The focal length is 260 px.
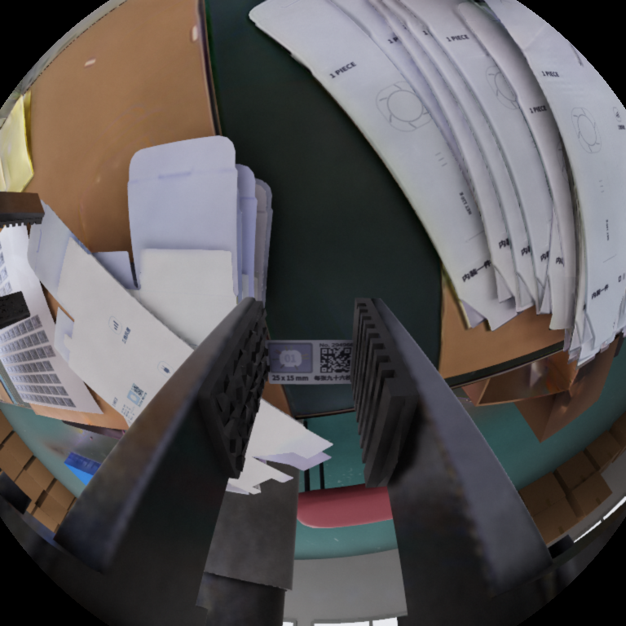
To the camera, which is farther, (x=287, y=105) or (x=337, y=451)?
(x=337, y=451)

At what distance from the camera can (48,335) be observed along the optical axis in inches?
6.63

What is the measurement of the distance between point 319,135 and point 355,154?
0.90 inches

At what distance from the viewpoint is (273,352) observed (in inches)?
2.72

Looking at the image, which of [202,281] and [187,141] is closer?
[187,141]

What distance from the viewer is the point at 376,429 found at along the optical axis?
0.04 meters

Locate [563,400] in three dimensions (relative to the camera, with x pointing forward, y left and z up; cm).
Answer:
(58.2, -91.8, -32.1)

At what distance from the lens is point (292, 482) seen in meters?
0.37

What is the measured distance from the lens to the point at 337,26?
8.2 cm

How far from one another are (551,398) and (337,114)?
1041mm

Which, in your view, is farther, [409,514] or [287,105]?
[287,105]

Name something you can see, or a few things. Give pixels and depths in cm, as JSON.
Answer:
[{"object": "small sticker", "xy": [335, 356], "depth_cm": 7.0}, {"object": "flat white box", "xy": [164, 204], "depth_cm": 9.9}]

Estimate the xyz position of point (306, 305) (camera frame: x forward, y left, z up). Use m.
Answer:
(0.159, 0.004, 0.005)

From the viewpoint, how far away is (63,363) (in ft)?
0.59

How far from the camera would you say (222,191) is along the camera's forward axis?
0.316 feet

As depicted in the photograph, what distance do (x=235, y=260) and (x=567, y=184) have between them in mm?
208

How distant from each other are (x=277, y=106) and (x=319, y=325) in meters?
0.14

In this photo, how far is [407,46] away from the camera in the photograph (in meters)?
0.08
